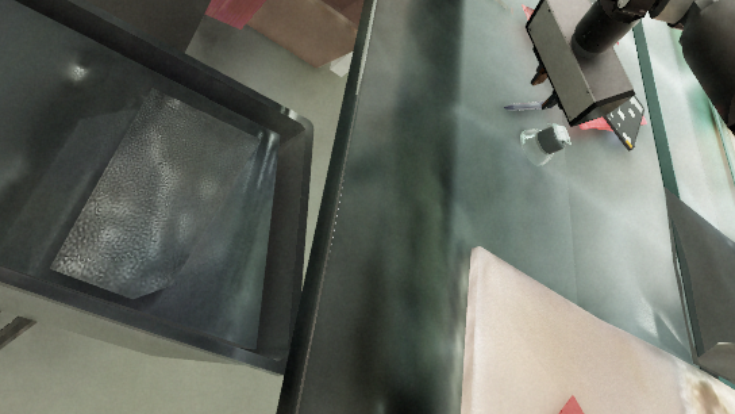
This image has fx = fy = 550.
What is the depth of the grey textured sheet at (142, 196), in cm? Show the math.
Real span ≈ 11.9 cm
Opposite edges: (102, 173), (203, 231)
Span in pixels = sqrt((203 - 102)^2 + (231 - 173)^2) = 116 px
Depth = focal length * real span / span in pixels = 550 * 11.9 / 116 = 56.4 cm
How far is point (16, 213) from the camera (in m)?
0.513
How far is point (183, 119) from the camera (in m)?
0.643
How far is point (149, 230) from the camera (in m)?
0.556
